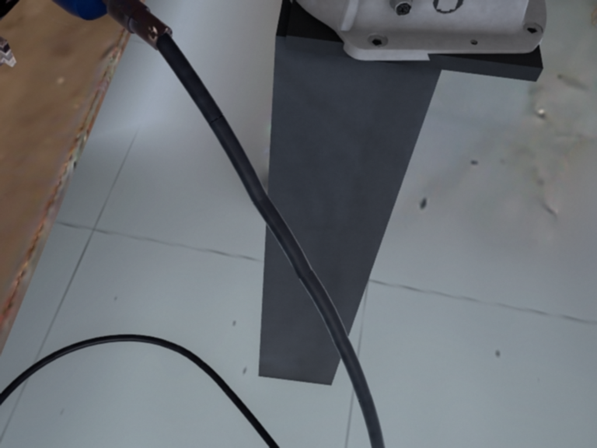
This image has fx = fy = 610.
Question: How far away from the viewer does the black hose near (338,338) sit?
Answer: 533 mm

Question: Can you estimate how far pixel (378,198) is from the black hose near (338,338)?
Answer: 190 mm

Question: Tell me the distance between the camera and pixel (320,96).
Answer: 548 mm

Question: Estimate how far from the lens pixel (415,15) is.
Answer: 477 mm

Question: Is pixel (392,31) farther from the camera than pixel (349,318), or is it the other way around?
Answer: pixel (349,318)

